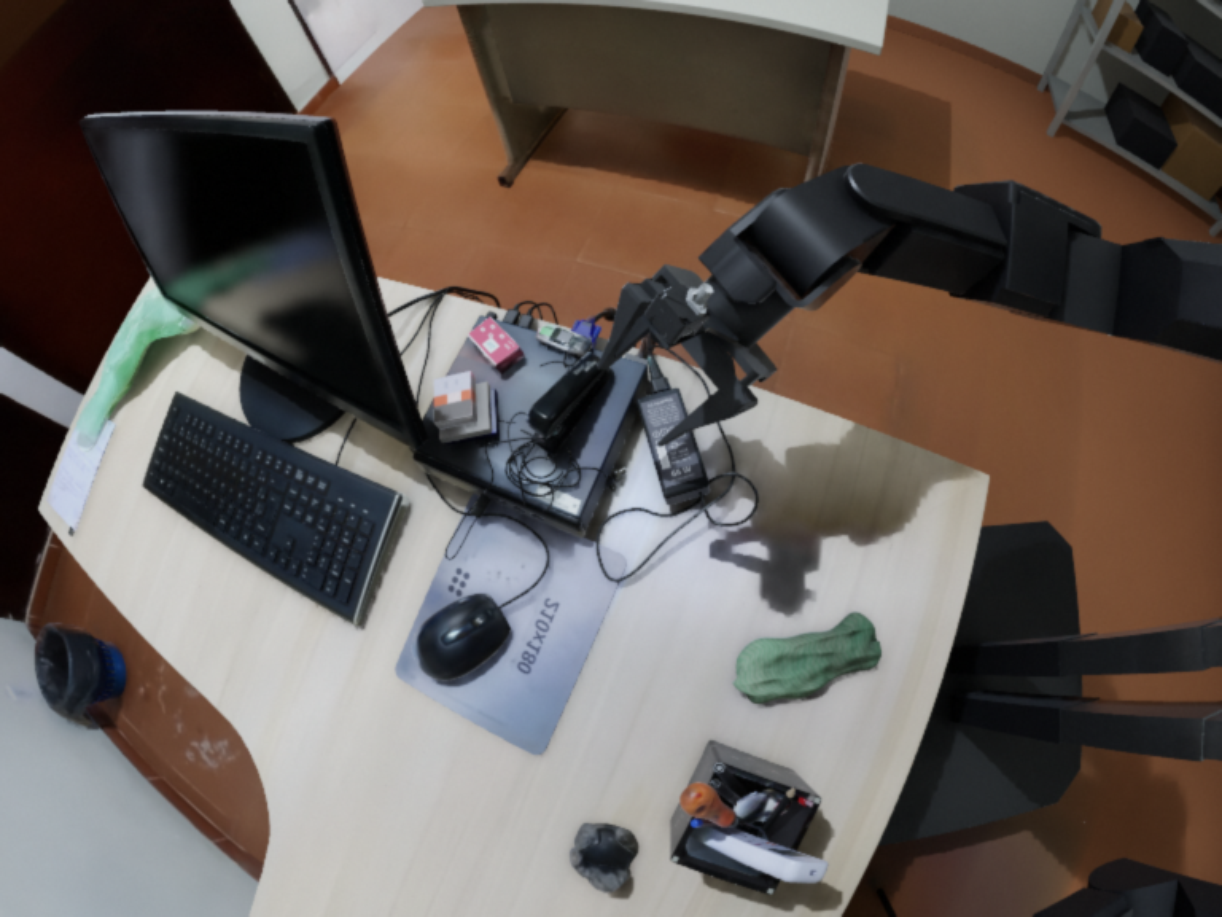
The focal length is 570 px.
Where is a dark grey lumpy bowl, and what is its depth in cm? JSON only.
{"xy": [603, 849], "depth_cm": 45.1}
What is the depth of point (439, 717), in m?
0.510
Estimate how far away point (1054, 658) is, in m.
0.575
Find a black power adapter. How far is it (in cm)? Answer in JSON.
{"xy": [684, 473], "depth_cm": 53.5}
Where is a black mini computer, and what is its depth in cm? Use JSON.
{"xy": [519, 381], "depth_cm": 57.7}
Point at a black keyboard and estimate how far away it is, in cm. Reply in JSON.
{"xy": [287, 526], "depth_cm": 57.4}
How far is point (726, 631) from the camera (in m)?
0.512
